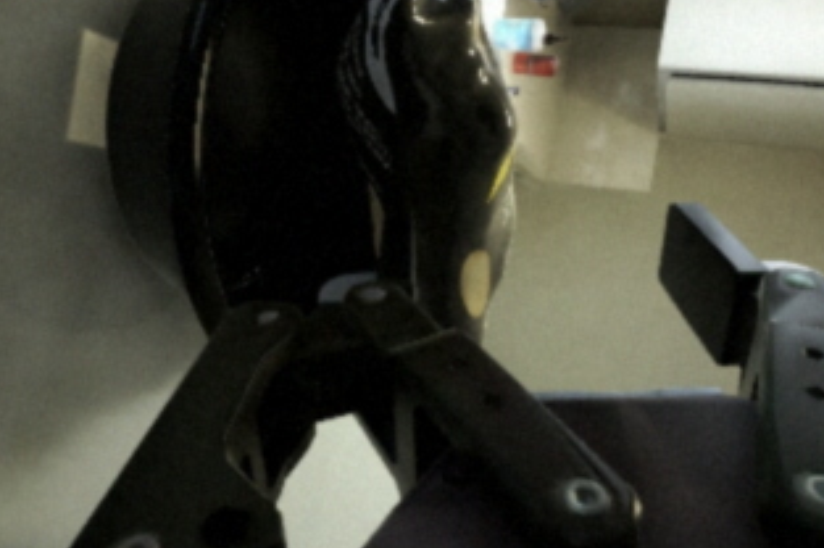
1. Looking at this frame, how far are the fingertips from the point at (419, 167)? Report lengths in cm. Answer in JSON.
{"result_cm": 3.4}
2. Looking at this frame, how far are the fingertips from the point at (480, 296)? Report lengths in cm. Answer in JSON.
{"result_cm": 4.8}
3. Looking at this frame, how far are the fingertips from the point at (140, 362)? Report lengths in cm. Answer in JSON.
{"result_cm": 14.5}
